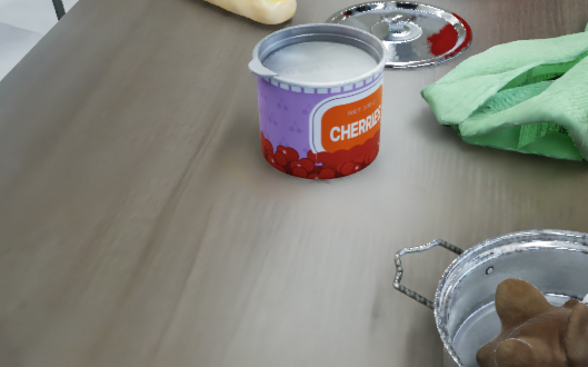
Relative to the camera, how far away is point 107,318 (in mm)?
349

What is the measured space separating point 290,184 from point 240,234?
45mm

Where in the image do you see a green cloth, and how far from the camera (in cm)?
(532, 106), 40.8 cm

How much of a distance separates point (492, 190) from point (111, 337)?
195 mm

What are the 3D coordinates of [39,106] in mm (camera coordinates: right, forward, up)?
(-148, 491, 45)

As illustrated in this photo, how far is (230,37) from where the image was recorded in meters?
0.559

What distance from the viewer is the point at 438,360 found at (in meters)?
0.327

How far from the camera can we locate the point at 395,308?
0.351 m

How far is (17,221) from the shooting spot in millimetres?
403

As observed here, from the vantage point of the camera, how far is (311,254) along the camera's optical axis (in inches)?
14.94

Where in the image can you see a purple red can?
[350, 136]

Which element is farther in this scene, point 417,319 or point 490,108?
point 490,108

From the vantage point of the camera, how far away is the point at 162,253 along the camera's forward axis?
38.2 cm

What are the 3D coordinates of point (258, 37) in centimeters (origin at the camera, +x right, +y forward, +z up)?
(-2.3, 55.8, 9.6)

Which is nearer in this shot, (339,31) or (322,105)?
(322,105)

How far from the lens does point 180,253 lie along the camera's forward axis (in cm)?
38.2

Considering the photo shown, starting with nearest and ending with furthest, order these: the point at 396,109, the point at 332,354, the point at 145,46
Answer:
the point at 332,354 → the point at 396,109 → the point at 145,46

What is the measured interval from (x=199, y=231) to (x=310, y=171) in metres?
0.066
